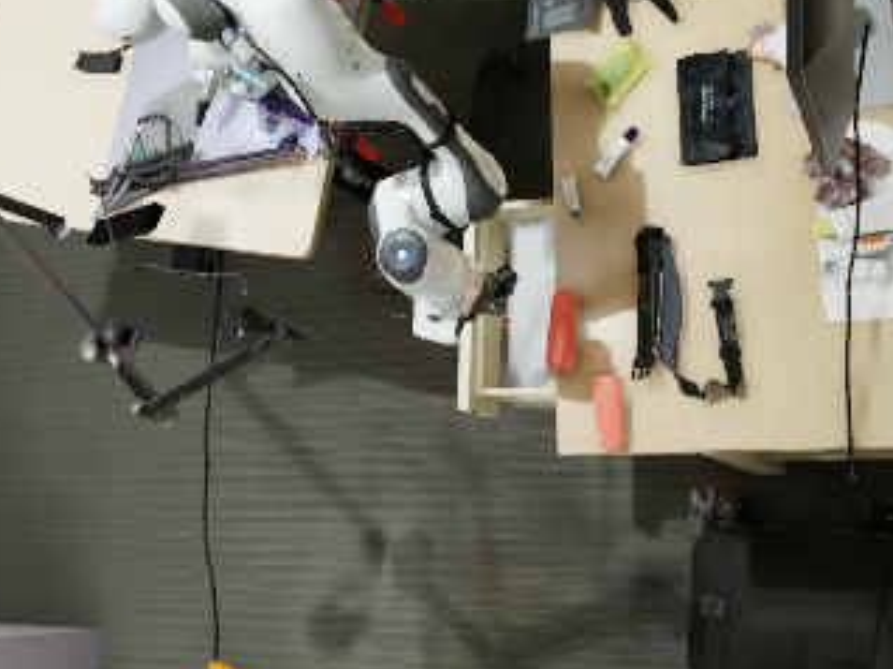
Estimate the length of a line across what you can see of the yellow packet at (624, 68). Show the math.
Actual size: about 8.2 cm
Opposite edges: (601, 95), (638, 53)
Apparent size = sqrt((638 - 601)^2 + (95 - 53)^2) = 56 px
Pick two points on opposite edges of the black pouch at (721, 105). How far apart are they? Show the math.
Actual size: about 10.5 cm
Opposite edges: (679, 108), (754, 104)
Apparent size = sqrt((754 - 679)^2 + (108 - 104)^2) = 75 px
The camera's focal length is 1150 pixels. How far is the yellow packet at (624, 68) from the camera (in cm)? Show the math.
Distance = focal length * actual size / apparent size = 1150 * 8.2 / 56 = 168.4 cm
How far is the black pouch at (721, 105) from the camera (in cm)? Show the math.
Distance = focal length * actual size / apparent size = 1150 * 10.5 / 75 = 161.0 cm
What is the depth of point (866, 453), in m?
1.923
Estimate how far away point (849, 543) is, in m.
1.978
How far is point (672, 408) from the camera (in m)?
1.628
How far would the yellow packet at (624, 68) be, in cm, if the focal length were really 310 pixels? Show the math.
Distance = focal length * actual size / apparent size = 310 * 8.2 / 56 = 45.4 cm
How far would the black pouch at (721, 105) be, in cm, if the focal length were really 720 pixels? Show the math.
Distance = focal length * actual size / apparent size = 720 * 10.5 / 75 = 100.8 cm
